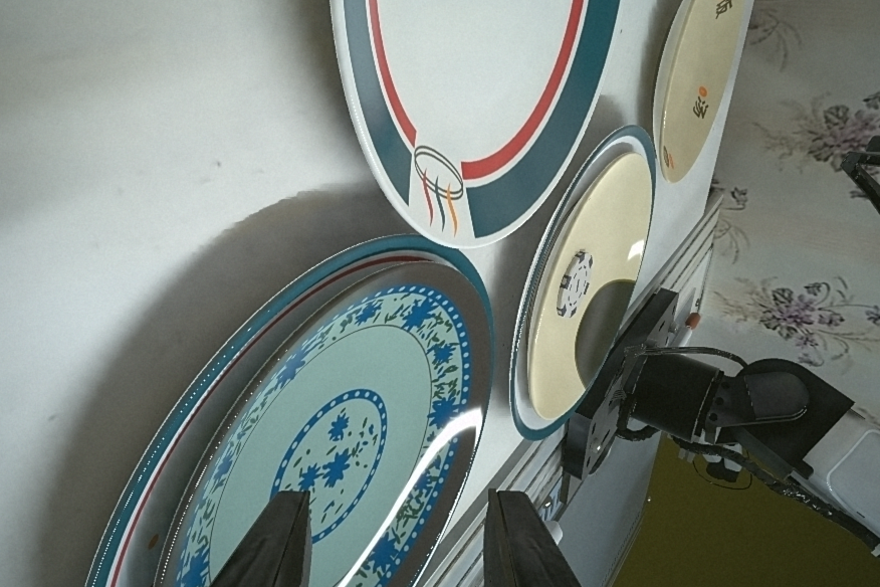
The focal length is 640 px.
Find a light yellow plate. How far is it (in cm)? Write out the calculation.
Pixel: (551, 367)
Edges: (541, 417), (630, 151)
Size in the image = √((630 − 541)² + (417 − 151)²) = 280 px
Actual size ≈ 14.9 cm
Distance from the camera = focal length × actual size / size in the image = 640 × 14.9 / 280 = 34.1 cm
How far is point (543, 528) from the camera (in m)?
0.087
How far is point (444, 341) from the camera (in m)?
0.238
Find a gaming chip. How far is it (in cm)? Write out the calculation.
Pixel: (575, 286)
Edges: (563, 317), (585, 251)
Size in the image = √((585 − 563)² + (317 − 251)²) = 70 px
Actual size ≈ 3.8 cm
Distance from the camera = focal length × actual size / size in the image = 640 × 3.8 / 70 = 34.7 cm
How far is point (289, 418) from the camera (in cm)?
18.7
